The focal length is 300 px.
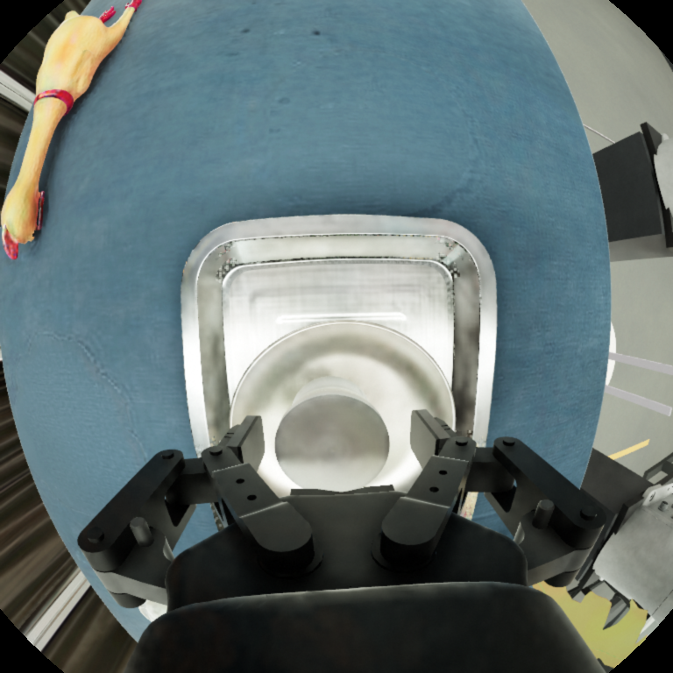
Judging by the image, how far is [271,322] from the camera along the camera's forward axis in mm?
174

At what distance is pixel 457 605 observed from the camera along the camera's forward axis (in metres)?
0.019

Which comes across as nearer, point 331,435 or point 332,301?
point 331,435

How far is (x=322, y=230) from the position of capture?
0.508 ft

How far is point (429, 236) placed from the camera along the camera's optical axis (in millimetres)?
158

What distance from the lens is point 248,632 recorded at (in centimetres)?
1.7

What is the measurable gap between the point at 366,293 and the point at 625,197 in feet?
1.304

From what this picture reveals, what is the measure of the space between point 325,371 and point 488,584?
0.510ft

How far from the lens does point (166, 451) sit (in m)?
0.093

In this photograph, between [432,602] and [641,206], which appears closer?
[432,602]

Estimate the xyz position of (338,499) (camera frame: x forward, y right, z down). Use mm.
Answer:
(75, 1, 46)

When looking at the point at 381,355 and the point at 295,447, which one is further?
the point at 381,355

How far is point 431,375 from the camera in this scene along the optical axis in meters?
0.171

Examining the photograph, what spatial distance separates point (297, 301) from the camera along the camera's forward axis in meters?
0.173

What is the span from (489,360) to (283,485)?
0.155 meters

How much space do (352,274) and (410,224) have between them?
0.045 metres

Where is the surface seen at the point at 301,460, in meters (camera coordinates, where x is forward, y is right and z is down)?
(0.129, -0.016, 0.057)
